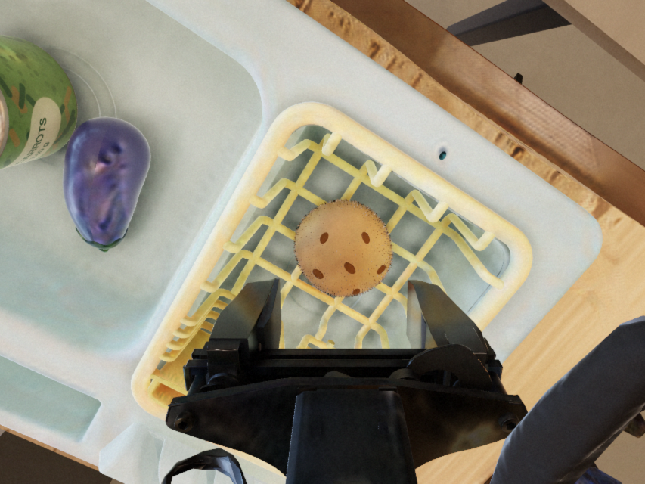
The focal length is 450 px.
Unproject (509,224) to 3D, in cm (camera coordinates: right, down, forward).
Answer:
(8.2, -0.7, 19.6)

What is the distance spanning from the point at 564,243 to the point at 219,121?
18.5 cm

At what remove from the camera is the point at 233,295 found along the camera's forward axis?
257 millimetres

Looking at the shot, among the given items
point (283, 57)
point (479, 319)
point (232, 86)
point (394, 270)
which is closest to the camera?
point (283, 57)

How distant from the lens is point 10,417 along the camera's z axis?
0.250m

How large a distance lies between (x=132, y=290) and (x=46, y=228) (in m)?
0.060

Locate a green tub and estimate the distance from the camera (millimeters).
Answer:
(20, 72), 207 millimeters

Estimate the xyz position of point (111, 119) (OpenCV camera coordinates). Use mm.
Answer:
(-105, -61, 230)

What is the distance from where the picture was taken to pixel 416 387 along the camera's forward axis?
123 millimetres

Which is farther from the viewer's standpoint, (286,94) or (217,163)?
(217,163)

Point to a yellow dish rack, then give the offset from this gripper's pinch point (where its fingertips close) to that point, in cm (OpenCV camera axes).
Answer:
(259, 167), offset (-3.5, -5.7, 0.1)

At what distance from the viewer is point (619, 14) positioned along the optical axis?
0.861 feet

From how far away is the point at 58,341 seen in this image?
234 mm

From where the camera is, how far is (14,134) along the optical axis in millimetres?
202

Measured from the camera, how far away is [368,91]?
18.6 centimetres

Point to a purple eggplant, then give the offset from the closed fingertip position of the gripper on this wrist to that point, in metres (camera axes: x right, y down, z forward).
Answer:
[108,187], offset (-0.114, -0.053, 0.038)

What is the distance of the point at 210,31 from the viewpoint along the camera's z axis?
181 millimetres

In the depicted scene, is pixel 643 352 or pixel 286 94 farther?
pixel 286 94

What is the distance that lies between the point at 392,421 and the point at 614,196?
0.263 m

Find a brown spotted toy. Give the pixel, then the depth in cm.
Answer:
[358, 240], 22.8 cm

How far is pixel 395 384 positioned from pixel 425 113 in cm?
11.5
